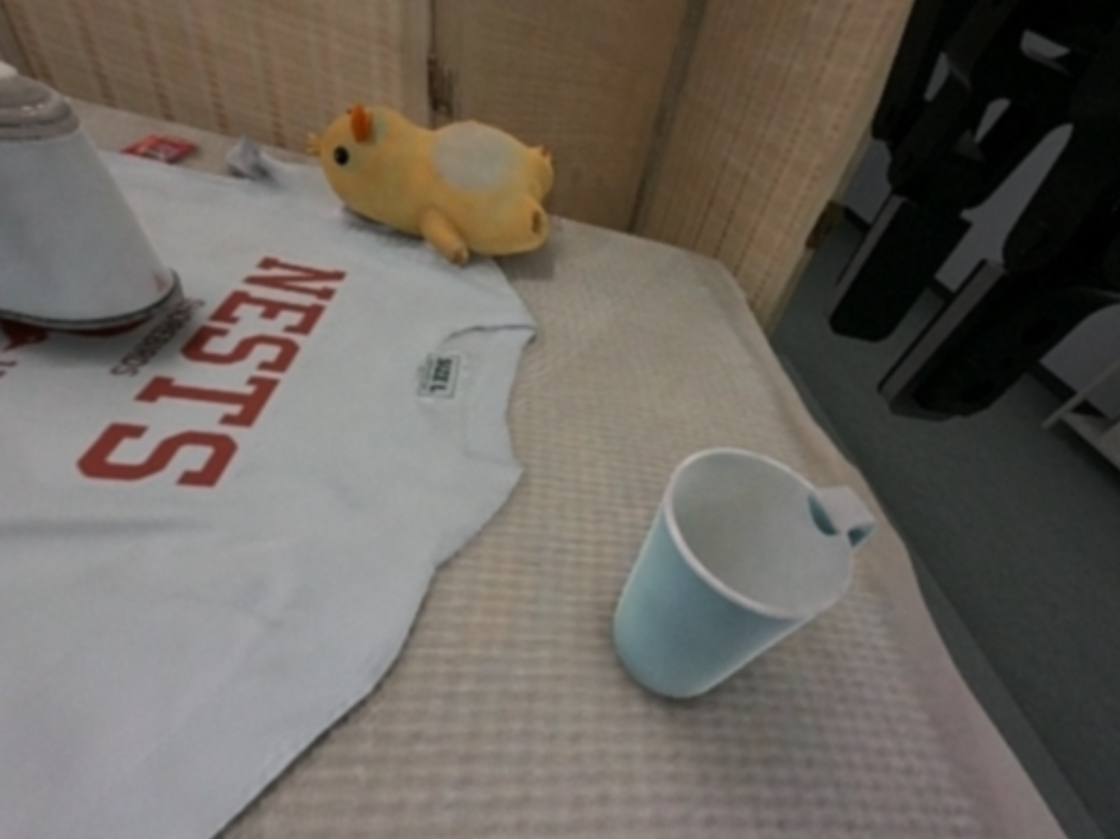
How long is the light blue pitcher cup, as best you can tell? I need it in cm. Number only.
11.4
Report the depth value at the light blue pitcher cup. I need it in cm. Number only.
23.7
What's the distance from my viewpoint to the yellow plush toy seen at (504,178)? I need it in cm. Number only.
44.0
How much jaw opening does the light blue pitcher cup require? I need it in cm. Number only.
6.9
camera to the white iron seen at (50,227) distance pls
I need it in cm. Number only.
23.2
Length of the straight line joining the light blue pitcher cup seen at (763,544) and the white iron seen at (50,227)? I need it in cm. Number only.
37.7
